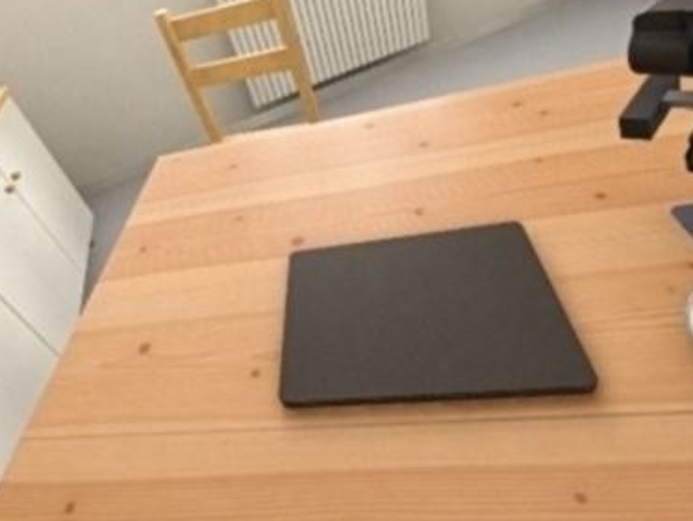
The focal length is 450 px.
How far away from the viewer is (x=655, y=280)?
56.0 centimetres

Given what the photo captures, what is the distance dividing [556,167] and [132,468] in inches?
25.92

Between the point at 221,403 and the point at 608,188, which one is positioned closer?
the point at 221,403

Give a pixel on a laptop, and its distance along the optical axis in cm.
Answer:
[456,342], 53.4 cm

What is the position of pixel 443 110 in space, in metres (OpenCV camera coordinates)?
(0.171, -0.288, 0.838)

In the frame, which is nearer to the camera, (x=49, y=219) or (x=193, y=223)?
(x=193, y=223)

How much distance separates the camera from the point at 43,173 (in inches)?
60.83

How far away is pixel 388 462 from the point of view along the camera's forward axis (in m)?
0.488

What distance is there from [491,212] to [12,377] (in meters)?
1.189

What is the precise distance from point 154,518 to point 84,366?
0.761ft

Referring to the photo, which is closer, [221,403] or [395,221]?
[221,403]

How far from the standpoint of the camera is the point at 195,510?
48.5cm

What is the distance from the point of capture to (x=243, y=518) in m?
0.476

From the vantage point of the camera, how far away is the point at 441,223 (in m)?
0.663

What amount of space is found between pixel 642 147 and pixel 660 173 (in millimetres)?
57

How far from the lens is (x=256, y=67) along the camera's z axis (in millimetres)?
1249

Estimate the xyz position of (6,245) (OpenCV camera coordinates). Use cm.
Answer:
(-100.5, -4.6, 120.9)

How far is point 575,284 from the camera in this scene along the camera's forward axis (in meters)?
0.572
